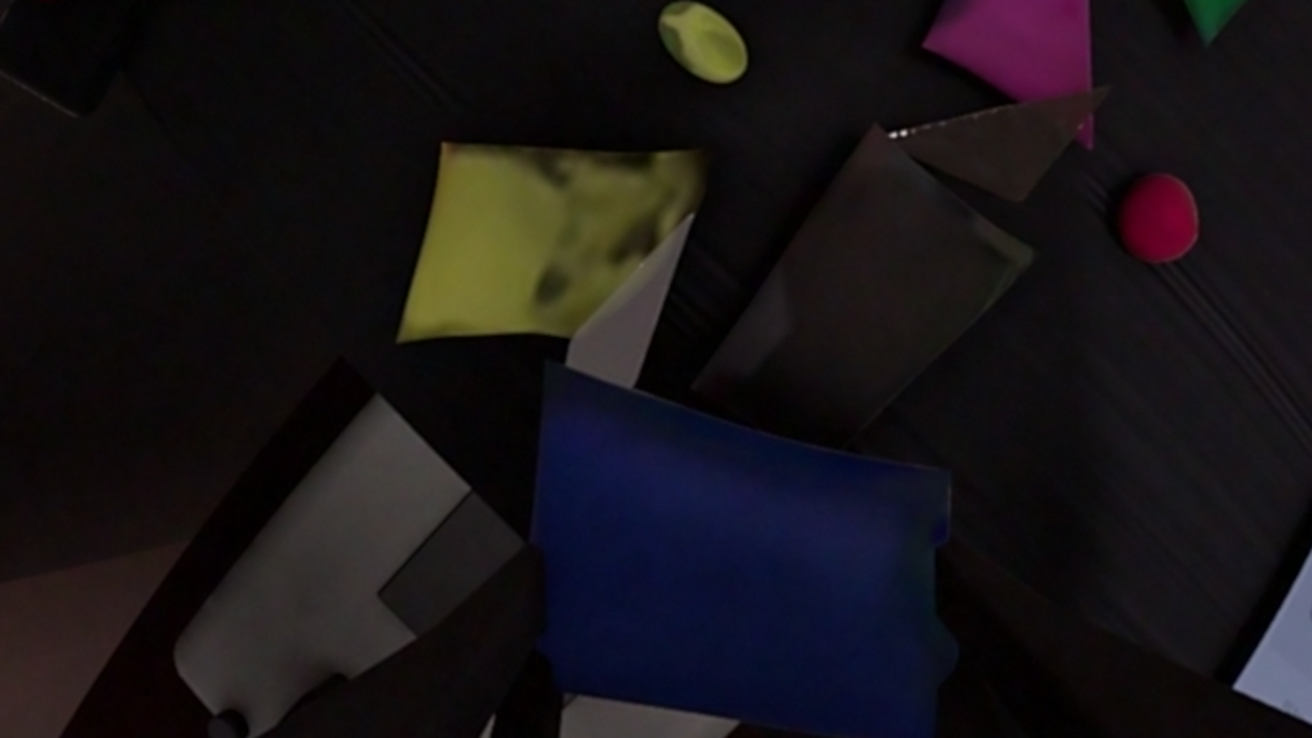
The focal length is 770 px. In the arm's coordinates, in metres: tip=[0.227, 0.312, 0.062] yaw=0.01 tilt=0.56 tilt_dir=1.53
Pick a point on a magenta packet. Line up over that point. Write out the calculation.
Magenta packet: pixel (1016, 28)
Spot straight below the gripper: (718, 500)
Error right in the image ≈ 0.080 m
Error up in the image ≈ 0.116 m
Image right, in the arm's axes = (cos(yaw), sin(yaw)) = (cos(0.01), sin(0.01)) = (1.000, 0.010)
Image up, in the arm's axes = (-sin(yaw), cos(yaw)) = (-0.010, 1.000)
Move = error right · image right + error up · image up = 0.080 · (1.000, 0.010) + 0.116 · (-0.010, 1.000) = (0.079, 0.117) m
Goal = tip + move = (0.227, 0.312) + (0.079, 0.117) = (0.306, 0.429) m
Distance to move = √(0.079² + 0.117²) = 0.141 m
Lined up before the move (within 0.02 m)? 0.141 ≥ 0.02, so no
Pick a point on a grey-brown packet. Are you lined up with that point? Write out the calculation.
Grey-brown packet: pixel (819, 349)
Spot straight below the gripper: (718, 500)
Error right in the image ≈ 0.023 m
Error up in the image ≈ 0.035 m
Image right, in the arm's axes = (cos(yaw), sin(yaw)) = (cos(0.01), sin(0.01)) = (1.000, 0.010)
Image up, in the arm's axes = (-sin(yaw), cos(yaw)) = (-0.010, 1.000)
Move = error right · image right + error up · image up = 0.023 · (1.000, 0.010) + 0.035 · (-0.010, 1.000) = (0.023, 0.035) m
Goal = tip + move = (0.227, 0.312) + (0.023, 0.035) = (0.250, 0.347) m
Distance to move = √(0.023² + 0.035²) = 0.042 m
Lined up (within 0.02 m)? 0.042 ≥ 0.02, so no
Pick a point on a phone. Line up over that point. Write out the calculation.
Phone: pixel (1307, 613)
Spot straight below the gripper: (718, 500)
Error right in the image ≈ 0.181 m
Error up in the image ≈ -0.056 m
Image right, in the arm's axes = (cos(yaw), sin(yaw)) = (cos(0.01), sin(0.01)) = (1.000, 0.010)
Image up, in the arm's axes = (-sin(yaw), cos(yaw)) = (-0.010, 1.000)
Move = error right · image right + error up · image up = 0.181 · (1.000, 0.010) + (-0.056) · (-0.010, 1.000) = (0.182, -0.054) m
Goal = tip + move = (0.227, 0.312) + (0.182, -0.054) = (0.409, 0.258) m
Distance to move = √(0.182² + (-0.054)²) = 0.190 m
Lined up before the move (within 0.02 m)? 0.190 ≥ 0.02, so no
